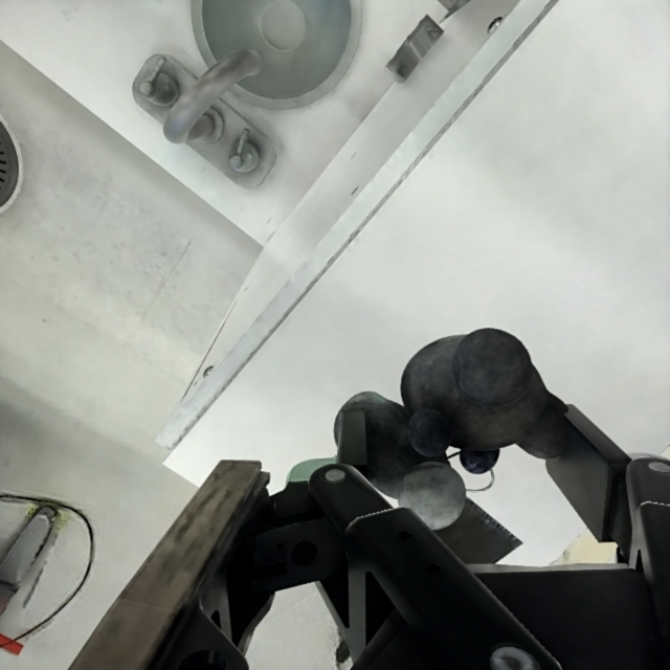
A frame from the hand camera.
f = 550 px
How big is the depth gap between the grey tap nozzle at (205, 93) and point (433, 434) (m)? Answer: 0.283 m
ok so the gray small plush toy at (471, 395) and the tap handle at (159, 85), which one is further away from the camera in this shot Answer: the tap handle
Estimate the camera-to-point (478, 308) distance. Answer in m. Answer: 0.248 m
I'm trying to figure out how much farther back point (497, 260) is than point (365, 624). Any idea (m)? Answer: 0.142 m
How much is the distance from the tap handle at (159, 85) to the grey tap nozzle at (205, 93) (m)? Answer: 0.136 m
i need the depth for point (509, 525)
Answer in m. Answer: 0.298 m
